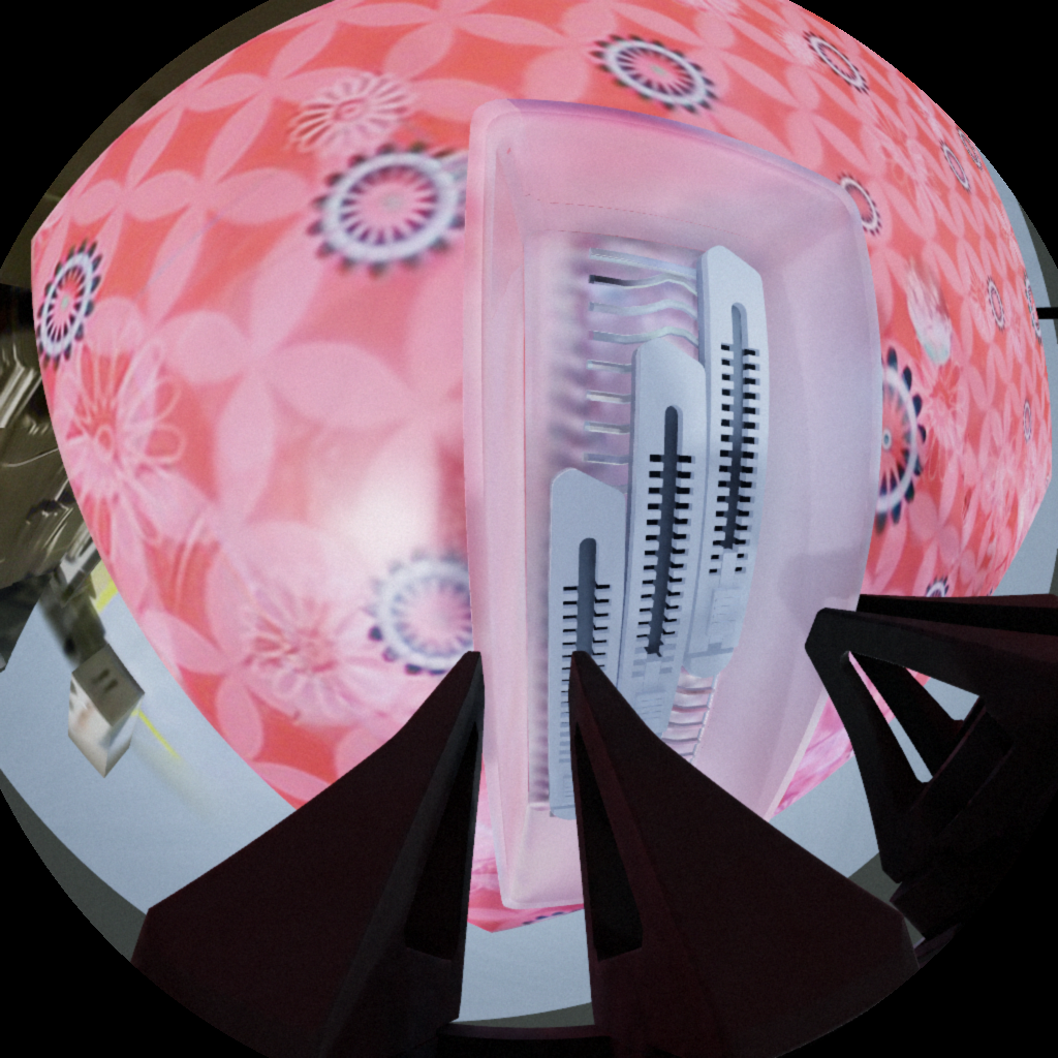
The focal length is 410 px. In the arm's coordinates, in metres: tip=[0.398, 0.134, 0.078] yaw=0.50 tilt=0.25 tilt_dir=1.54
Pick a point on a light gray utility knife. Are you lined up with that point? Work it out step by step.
Light gray utility knife: pixel (730, 497)
Where the gripper would land: (512, 608)
Error right in the picture ≈ 0.074 m
Error up in the picture ≈ 0.030 m
Picture right, in the arm's axes = (cos(yaw), sin(yaw)) = (cos(0.50), sin(0.50)) = (0.878, 0.479)
Picture up, in the arm's axes = (-sin(yaw), cos(yaw)) = (-0.479, 0.878)
Move = error right × picture right + error up × picture up = 0.074 × (0.878, 0.479) + 0.030 × (-0.479, 0.878) = (0.051, 0.062) m
Goal = tip + move = (0.398, 0.134) + (0.051, 0.062) = (0.449, 0.196) m
Distance to move = √(0.051² + 0.062²) = 0.080 m
Lined up (within 0.02 m)? 0.080 ≥ 0.02, so no
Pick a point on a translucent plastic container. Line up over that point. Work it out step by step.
Translucent plastic container: pixel (506, 214)
Where the gripper would land: (512, 608)
Error right in the picture ≈ -0.001 m
Error up in the picture ≈ 0.112 m
Picture right, in the arm's axes = (cos(yaw), sin(yaw)) = (cos(0.50), sin(0.50)) = (0.878, 0.479)
Picture up, in the arm's axes = (-sin(yaw), cos(yaw)) = (-0.479, 0.878)
Move = error right × picture right + error up × picture up = -0.001 × (0.878, 0.479) + 0.112 × (-0.479, 0.878) = (-0.055, 0.098) m
Goal = tip + move = (0.398, 0.134) + (-0.055, 0.098) = (0.343, 0.232) m
Distance to move = √((-0.055)² + 0.098²) = 0.112 m
Lined up before moving (within 0.02 m)? 0.112 ≥ 0.02, so no
